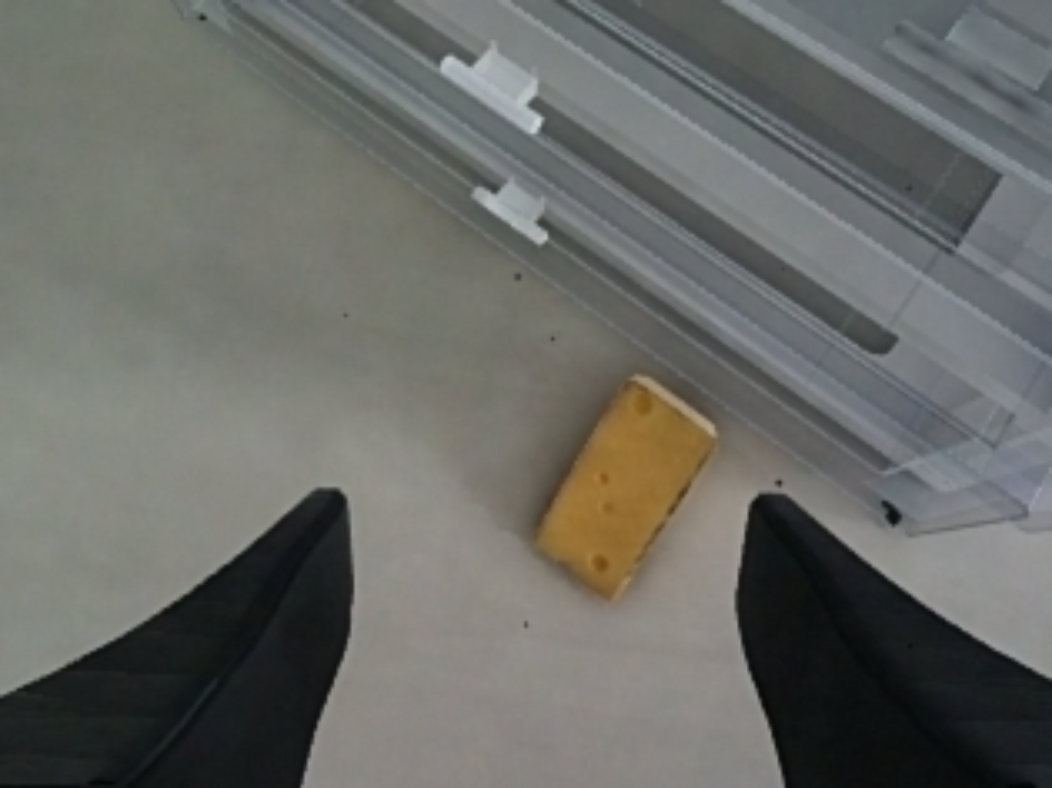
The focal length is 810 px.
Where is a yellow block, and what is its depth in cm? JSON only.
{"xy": [636, 452], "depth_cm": 24.6}
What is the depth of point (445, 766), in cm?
25.0
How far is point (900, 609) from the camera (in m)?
0.090
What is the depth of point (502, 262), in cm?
30.3
